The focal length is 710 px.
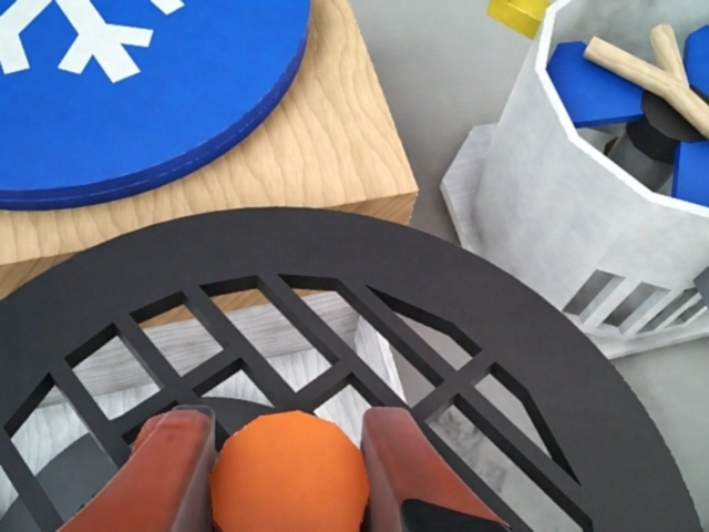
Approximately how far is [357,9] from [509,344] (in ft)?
0.992

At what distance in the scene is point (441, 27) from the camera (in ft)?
1.318

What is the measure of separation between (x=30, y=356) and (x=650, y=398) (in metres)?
0.258

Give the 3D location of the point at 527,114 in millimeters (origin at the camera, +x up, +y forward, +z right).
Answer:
(55, 260, 64)

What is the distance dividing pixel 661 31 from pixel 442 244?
172mm

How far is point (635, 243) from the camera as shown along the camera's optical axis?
0.246m

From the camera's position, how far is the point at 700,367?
0.315 meters

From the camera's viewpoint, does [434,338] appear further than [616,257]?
Yes

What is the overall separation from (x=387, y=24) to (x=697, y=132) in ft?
0.637

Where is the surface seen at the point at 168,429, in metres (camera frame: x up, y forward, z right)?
(-0.024, 0.104, -0.027)

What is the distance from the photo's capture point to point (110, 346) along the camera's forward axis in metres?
0.239

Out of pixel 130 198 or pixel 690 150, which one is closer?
pixel 130 198

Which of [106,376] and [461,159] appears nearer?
[106,376]

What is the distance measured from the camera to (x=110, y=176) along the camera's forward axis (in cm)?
17.8

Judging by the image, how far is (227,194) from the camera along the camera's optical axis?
190 mm

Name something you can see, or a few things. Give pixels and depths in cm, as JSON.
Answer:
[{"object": "grille", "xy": [555, 386], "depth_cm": 14.3}, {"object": "forked twig", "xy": [676, 83], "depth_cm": 26.2}, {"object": "cover", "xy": [93, 197], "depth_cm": 18.2}]

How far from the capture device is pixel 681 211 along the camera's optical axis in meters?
0.226

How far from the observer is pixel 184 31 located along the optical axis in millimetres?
203
